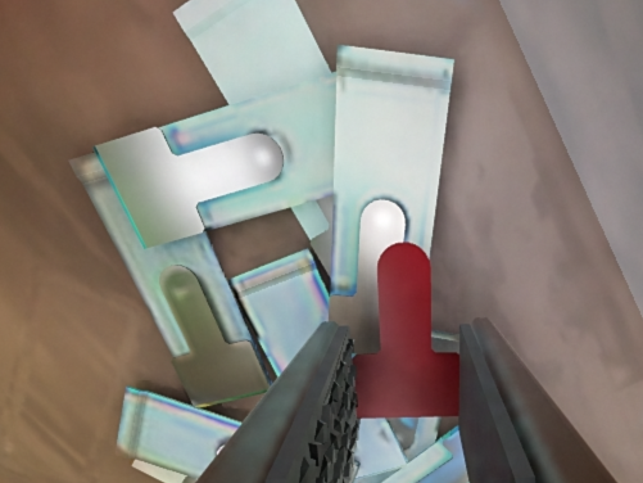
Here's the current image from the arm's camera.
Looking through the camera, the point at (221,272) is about 115 mm away.
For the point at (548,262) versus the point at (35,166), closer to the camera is the point at (548,262).
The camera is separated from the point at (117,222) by 117 mm.
